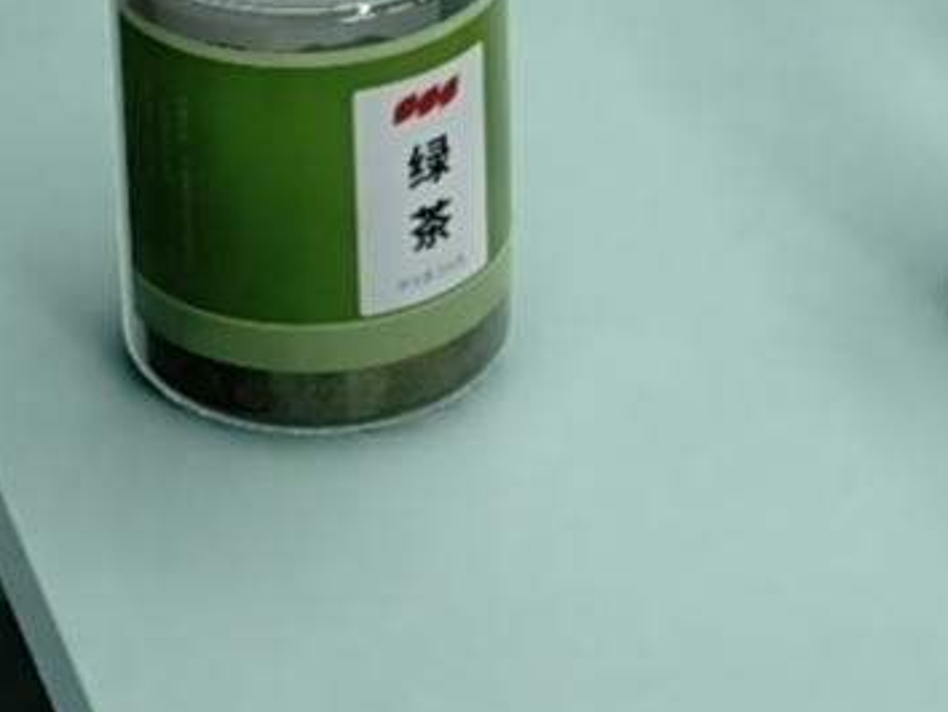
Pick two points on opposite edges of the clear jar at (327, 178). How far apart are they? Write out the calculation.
Physical size: about 8.1 cm
Edges: (117, 187), (511, 171)
Apparent size = sqrt((511 - 117)^2 + (187 - 171)^2) = 394 px
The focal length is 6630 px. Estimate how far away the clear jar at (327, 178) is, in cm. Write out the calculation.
Distance = focal length * physical size / apparent size = 6630 * 8.1 / 394 = 136.3 cm
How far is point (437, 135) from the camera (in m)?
1.349
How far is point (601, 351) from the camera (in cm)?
140.3
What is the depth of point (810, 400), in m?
1.385
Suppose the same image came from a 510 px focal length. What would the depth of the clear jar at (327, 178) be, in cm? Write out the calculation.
Distance = focal length * physical size / apparent size = 510 * 8.1 / 394 = 10.5 cm
